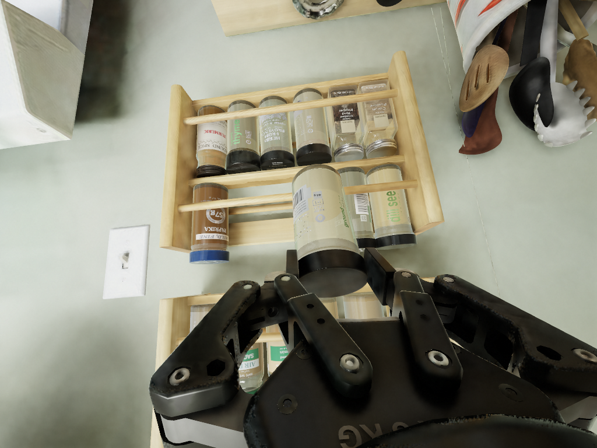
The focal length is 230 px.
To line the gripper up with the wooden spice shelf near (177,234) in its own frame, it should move 16.5 centimetres to the left and 2.3 centimetres down.
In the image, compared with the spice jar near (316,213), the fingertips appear lower.
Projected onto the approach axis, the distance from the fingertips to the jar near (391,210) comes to 12.1 centimetres.
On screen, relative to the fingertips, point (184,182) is higher.
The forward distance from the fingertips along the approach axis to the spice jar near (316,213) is 1.5 centimetres.
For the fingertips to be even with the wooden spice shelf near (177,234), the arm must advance 12.7 centimetres.
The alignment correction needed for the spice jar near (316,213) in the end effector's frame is 0.8 centimetres to the left and 3.0 centimetres up.
